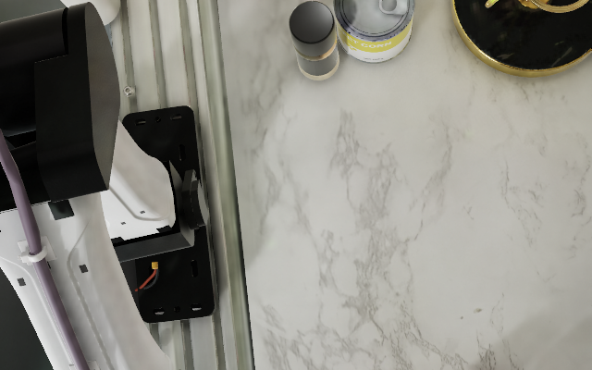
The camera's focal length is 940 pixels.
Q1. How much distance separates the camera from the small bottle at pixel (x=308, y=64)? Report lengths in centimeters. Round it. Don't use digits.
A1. Eighty-six centimetres.

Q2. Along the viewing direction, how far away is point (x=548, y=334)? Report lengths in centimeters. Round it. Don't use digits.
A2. Eighty-five centimetres.

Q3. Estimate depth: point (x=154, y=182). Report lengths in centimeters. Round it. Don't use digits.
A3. Seventy centimetres.

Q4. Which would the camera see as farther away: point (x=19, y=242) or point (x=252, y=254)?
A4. Point (x=252, y=254).

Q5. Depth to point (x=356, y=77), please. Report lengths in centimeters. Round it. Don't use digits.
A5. Ninety-one centimetres.

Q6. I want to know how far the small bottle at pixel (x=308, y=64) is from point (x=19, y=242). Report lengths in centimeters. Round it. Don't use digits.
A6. Forty-four centimetres.

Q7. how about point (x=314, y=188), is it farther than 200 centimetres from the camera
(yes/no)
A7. No.

